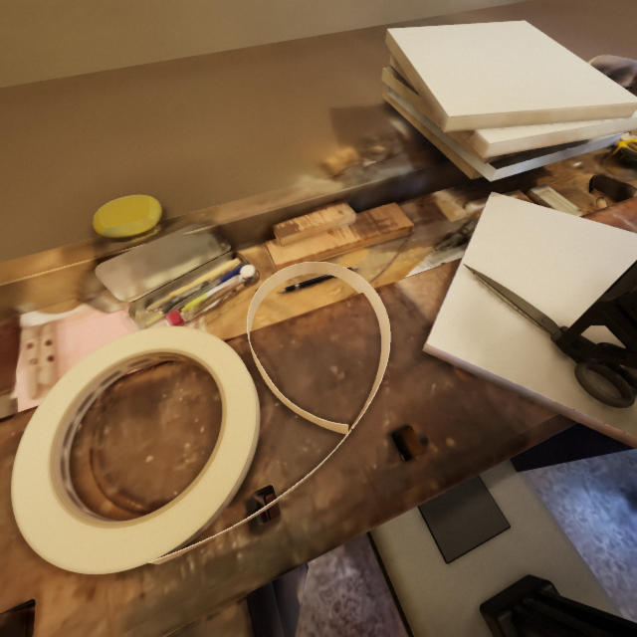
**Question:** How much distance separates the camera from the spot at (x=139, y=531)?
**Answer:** approximately 239 millimetres

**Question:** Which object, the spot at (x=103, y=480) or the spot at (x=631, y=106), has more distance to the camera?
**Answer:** the spot at (x=631, y=106)

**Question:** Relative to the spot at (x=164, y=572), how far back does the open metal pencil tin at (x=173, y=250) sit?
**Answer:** approximately 203 millimetres

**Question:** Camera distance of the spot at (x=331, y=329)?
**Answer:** approximately 359 millimetres

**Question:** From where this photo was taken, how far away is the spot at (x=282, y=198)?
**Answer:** approximately 488 millimetres

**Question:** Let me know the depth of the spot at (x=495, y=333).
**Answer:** approximately 333 millimetres

